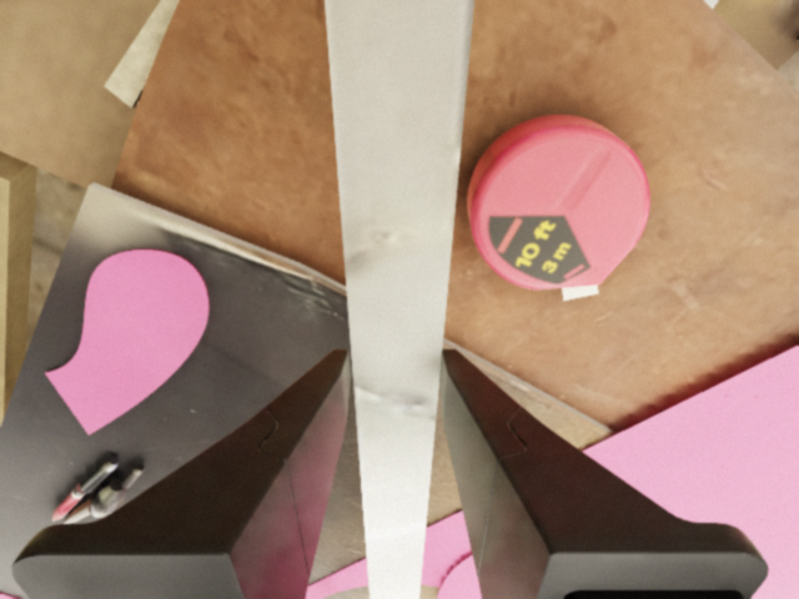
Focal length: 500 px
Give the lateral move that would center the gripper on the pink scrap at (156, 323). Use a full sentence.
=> The horizontal offset in the image from the tool tip to the pink scrap at (156, 323) is 97 millimetres left.
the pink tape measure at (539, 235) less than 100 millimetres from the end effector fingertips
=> Yes
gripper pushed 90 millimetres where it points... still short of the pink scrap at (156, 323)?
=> No
